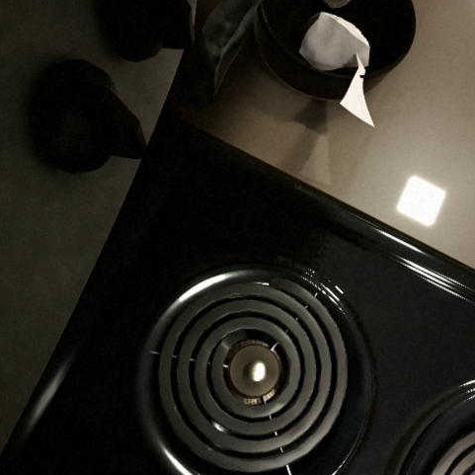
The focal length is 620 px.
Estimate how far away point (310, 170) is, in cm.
53.0
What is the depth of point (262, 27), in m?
0.513
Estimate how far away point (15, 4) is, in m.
0.243
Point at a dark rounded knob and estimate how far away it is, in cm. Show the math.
Position in the image: (99, 121)
Endpoints: (71, 59), (99, 167)
Size in pixels = sqrt((99 - 71)^2 + (167 - 59)^2) = 112 px
Actual size: about 5.0 cm
Distance = focal length * actual size / size in pixels = 620 * 5.0 / 112 = 27.7 cm
